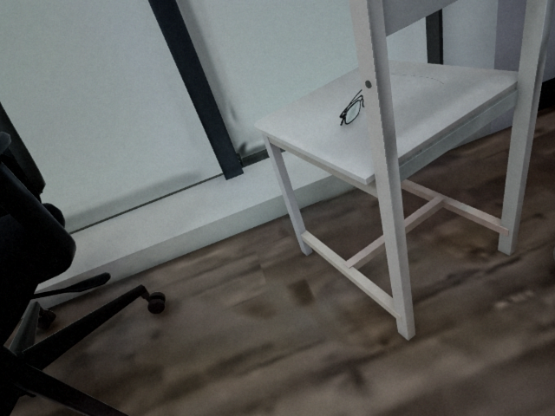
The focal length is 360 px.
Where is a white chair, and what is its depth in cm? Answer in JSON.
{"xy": [383, 142], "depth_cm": 48.6}
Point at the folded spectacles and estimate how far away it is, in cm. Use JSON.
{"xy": [355, 110], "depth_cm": 70.1}
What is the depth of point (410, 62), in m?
0.854
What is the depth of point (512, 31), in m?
1.114
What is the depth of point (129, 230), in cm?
134.0
